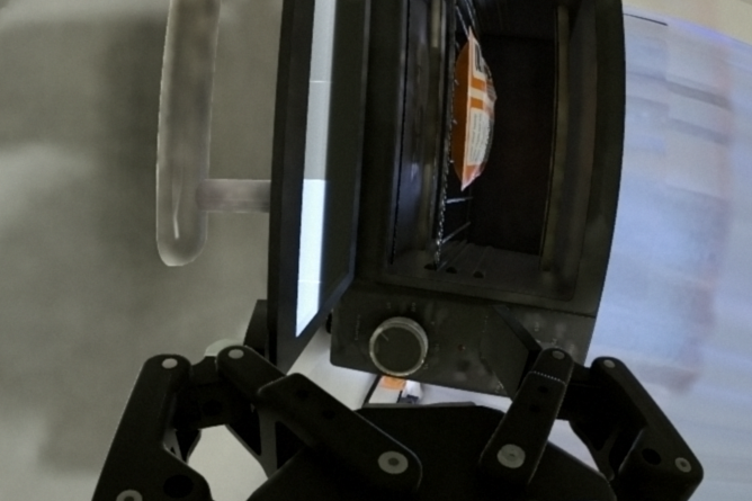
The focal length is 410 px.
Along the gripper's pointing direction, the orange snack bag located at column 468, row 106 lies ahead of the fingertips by 5.0 inches.
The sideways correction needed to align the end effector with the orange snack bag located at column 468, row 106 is 3.1 inches to the right.
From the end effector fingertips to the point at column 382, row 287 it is 4.7 inches.
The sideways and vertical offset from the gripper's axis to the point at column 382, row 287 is 0.8 inches to the right and 1.5 inches down.
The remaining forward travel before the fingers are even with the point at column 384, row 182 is 4.8 inches.
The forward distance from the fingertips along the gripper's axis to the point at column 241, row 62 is 2.3 inches.
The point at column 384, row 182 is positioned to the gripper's right.
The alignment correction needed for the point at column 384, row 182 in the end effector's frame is 0.8 inches to the right and 1.4 inches up.
